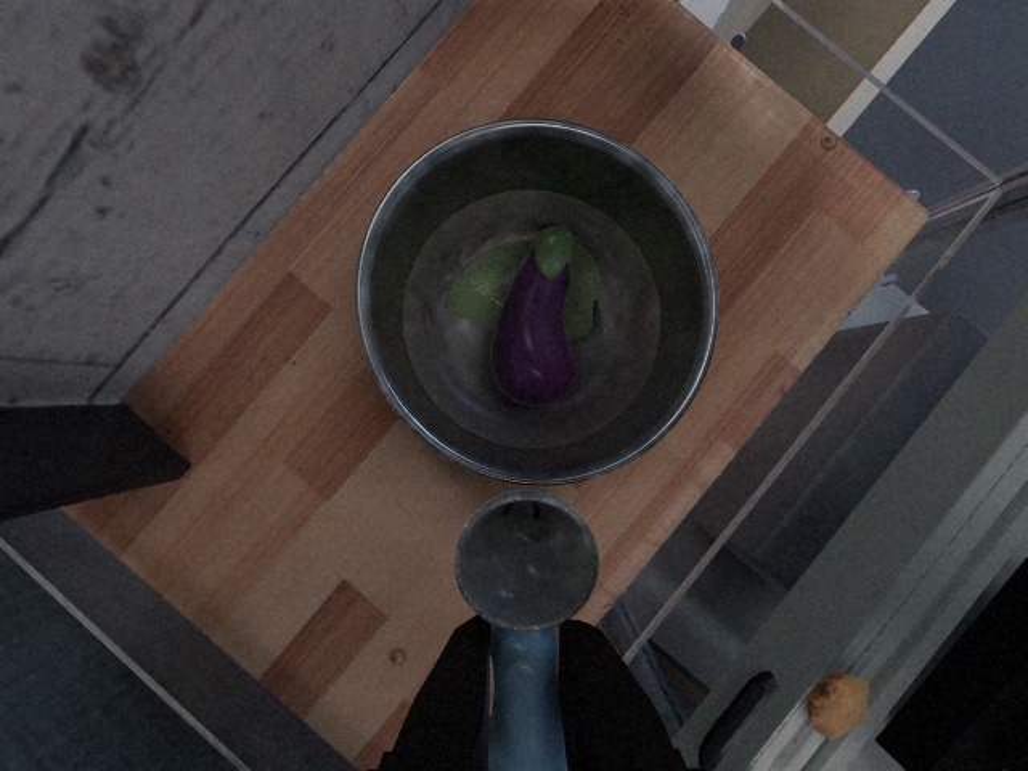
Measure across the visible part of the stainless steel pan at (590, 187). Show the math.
Physical span ~ 12.2 cm
Opposite edges: (405, 168), (667, 431)
Span in the image = sqrt((667 - 405)**2 + (431 - 168)**2) = 371 px
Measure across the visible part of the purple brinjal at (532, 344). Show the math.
Physical span ~ 7.3 cm
Opposite edges: (532, 406), (534, 236)
Span in the image = sqrt((534 - 532)**2 + (406 - 236)**2) = 170 px
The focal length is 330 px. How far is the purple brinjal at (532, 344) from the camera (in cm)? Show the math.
Depth = focal length * physical span / span in the image = 330 * 7.3 / 170 = 14.2 cm
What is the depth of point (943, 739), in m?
0.152
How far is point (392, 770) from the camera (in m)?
0.056
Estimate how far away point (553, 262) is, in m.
0.136
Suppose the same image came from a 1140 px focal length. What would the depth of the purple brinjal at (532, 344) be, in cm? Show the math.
Depth = focal length * physical span / span in the image = 1140 * 7.3 / 170 = 49.0 cm
